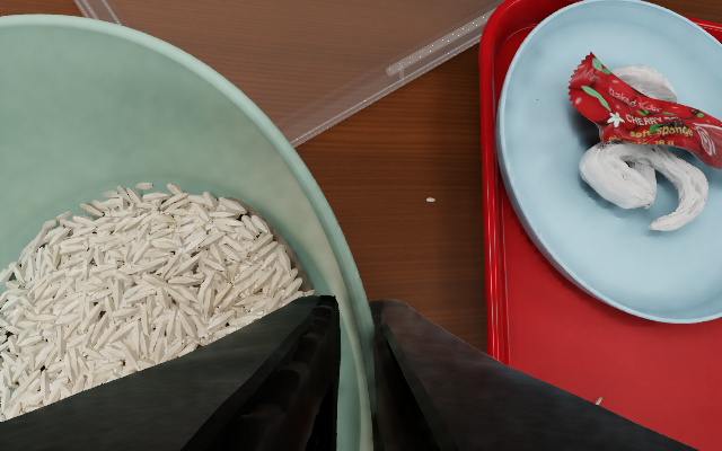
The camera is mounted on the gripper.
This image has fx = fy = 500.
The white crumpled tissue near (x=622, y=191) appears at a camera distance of twenty-six centimetres.
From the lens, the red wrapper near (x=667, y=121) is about twenty-six centimetres away.
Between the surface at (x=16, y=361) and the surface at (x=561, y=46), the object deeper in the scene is the surface at (x=561, y=46).
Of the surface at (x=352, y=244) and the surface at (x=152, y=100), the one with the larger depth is the surface at (x=352, y=244).
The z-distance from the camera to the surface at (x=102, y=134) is ten centimetres.
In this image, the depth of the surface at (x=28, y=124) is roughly nine centimetres.
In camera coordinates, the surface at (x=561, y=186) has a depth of twenty-seven centimetres.
